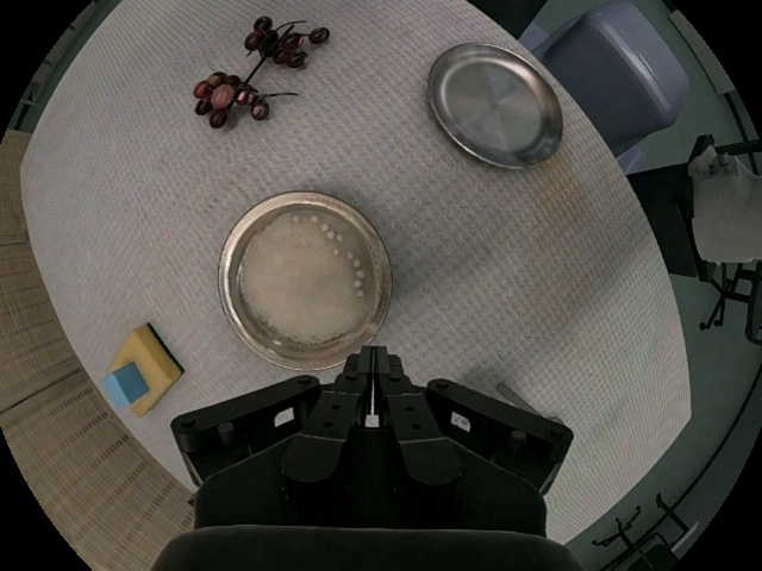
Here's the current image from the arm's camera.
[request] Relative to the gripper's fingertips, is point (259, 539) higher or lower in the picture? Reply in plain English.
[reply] Point (259, 539) is lower in the picture.
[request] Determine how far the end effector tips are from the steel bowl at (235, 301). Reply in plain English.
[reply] The straight-line distance between the gripper tips and the steel bowl at (235, 301) is 127 millimeters.
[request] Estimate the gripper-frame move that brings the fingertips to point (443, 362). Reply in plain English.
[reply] In the end effector's own frame, reaching point (443, 362) takes a move of 63 millimeters to the right, 41 millimeters down and 95 millimeters forward.
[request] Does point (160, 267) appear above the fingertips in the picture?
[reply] Yes.
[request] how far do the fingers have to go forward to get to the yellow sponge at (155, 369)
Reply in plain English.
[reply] The forward distance from the fingertips along the gripper's pointing direction to the yellow sponge at (155, 369) is 65 millimeters.
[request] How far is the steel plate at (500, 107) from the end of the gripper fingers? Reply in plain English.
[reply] The gap from the gripper tips to the steel plate at (500, 107) is around 252 millimeters.
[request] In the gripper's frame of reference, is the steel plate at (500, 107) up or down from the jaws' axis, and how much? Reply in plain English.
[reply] The TCP, moving up or down in the gripper's own frame to center on the steel plate at (500, 107), needs to go 201 millimeters up.
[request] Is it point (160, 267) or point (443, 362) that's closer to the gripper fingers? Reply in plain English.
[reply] Considering point (160, 267) and point (443, 362), the one nearest the gripper tips turns out to be point (443, 362).
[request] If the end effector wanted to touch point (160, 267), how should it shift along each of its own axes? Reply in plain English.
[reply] Measured from the fingertips in the gripper frame, point (160, 267) lies 225 millimeters to the left, 51 millimeters up and 94 millimeters forward.
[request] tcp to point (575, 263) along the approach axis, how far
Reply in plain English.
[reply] The forward distance from the fingertips along the gripper's pointing direction to point (575, 263) is 95 millimeters.
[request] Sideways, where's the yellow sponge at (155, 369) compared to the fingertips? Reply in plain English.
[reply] The off-center distance of the yellow sponge at (155, 369) from the gripper centerline is 229 millimeters to the left.
